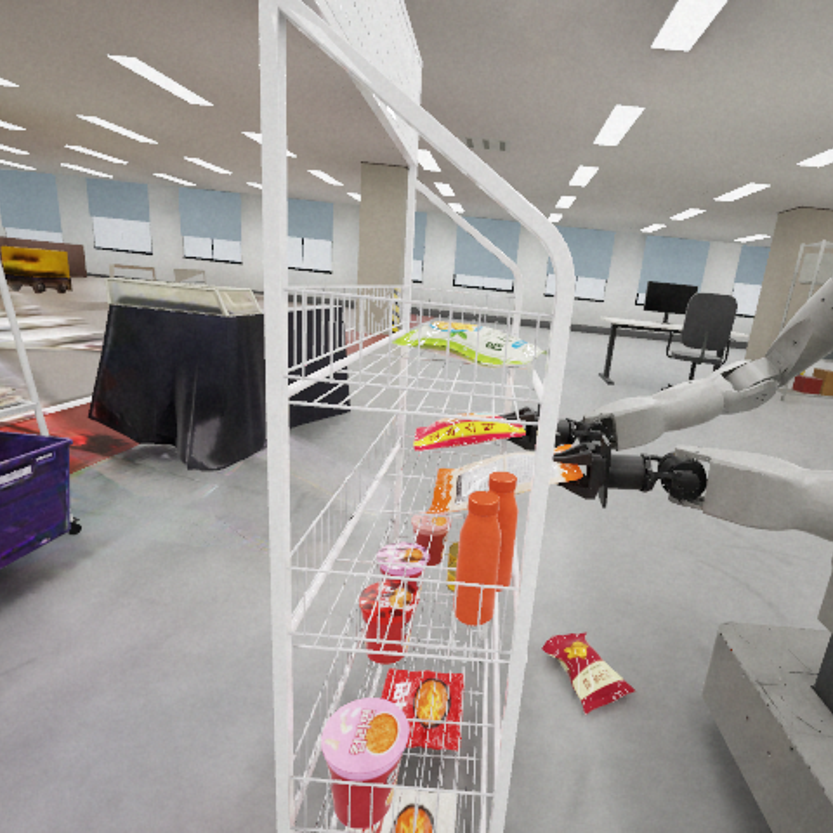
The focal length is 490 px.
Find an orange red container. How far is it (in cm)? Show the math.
Position in the image: (483, 550)
Endpoints: (458, 546), (499, 550)
Size in pixels = sqrt((499 - 458)^2 + (550 - 546)^2) = 41 px
Real size ≈ 4.7 cm
Distance from the camera = focal length * real size / size in pixels = 490 * 4.7 / 41 = 56.2 cm
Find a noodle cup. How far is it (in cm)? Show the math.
Position in the image: (375, 755)
Endpoints: (321, 736), (405, 743)
Size in pixels = sqrt((405 - 321)^2 + (743 - 736)^2) = 84 px
Real size ≈ 10.2 cm
Distance from the camera = focal length * real size / size in pixels = 490 * 10.2 / 84 = 59.5 cm
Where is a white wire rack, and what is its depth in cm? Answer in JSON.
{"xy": [391, 104], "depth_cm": 37.7}
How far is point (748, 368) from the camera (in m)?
1.161
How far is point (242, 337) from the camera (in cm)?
220.4
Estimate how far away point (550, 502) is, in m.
2.361
